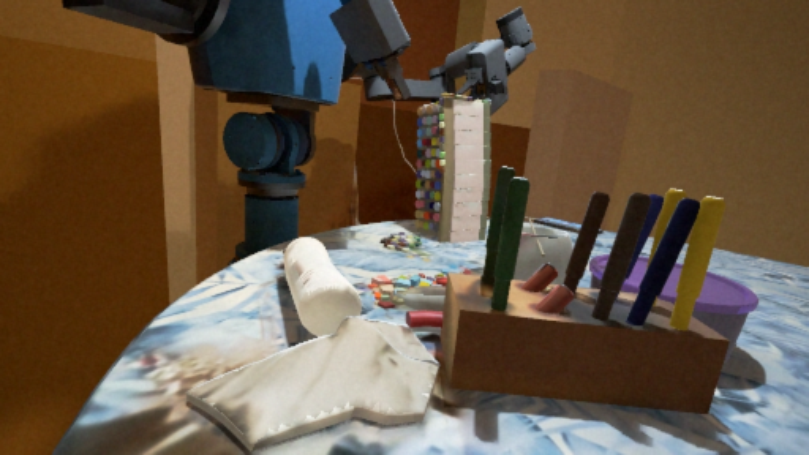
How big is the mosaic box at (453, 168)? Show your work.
Real span ≈ 27.1 cm
Edges: (451, 243), (455, 95)
Span in the image = sqrt((455 - 451)^2 + (243 - 95)^2) = 148 px
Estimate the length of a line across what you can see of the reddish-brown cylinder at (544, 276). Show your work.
Real span ≈ 3.1 cm
Edges: (529, 292), (554, 267)
Span in the image = sqrt((554 - 529)^2 + (292 - 267)^2) = 35 px
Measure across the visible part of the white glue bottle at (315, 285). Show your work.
Real span ≈ 5.1 cm
Edges: (293, 302), (337, 270)
Span in the image = sqrt((337 - 293)^2 + (302 - 270)^2) = 54 px
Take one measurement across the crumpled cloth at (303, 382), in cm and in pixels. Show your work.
Real span ≈ 18.2 cm
Edges: (192, 403), (434, 359)
Span in the image = sqrt((434 - 192)^2 + (403 - 359)^2) = 246 px
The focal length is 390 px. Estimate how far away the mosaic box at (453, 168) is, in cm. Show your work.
Depth = focal length * real span / span in the image = 390 * 27.1 / 148 = 71.4 cm
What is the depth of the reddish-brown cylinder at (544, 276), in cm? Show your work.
Depth = focal length * real span / span in the image = 390 * 3.1 / 35 = 34.5 cm
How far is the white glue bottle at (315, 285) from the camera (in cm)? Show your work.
Depth = focal length * real span / span in the image = 390 * 5.1 / 54 = 36.8 cm
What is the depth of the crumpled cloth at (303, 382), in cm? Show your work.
Depth = focal length * real span / span in the image = 390 * 18.2 / 246 = 28.9 cm
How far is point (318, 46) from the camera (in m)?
0.675
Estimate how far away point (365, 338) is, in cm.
32.3
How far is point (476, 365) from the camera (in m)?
0.305
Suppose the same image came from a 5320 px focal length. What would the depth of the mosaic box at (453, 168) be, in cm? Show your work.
Depth = focal length * real span / span in the image = 5320 * 27.1 / 148 = 974.1 cm
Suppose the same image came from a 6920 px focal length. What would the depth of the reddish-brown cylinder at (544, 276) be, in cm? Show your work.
Depth = focal length * real span / span in the image = 6920 * 3.1 / 35 = 612.9 cm
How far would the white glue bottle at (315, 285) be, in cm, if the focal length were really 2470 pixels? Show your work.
Depth = focal length * real span / span in the image = 2470 * 5.1 / 54 = 233.3 cm
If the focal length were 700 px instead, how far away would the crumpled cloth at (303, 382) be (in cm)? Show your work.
Depth = focal length * real span / span in the image = 700 * 18.2 / 246 = 51.8 cm
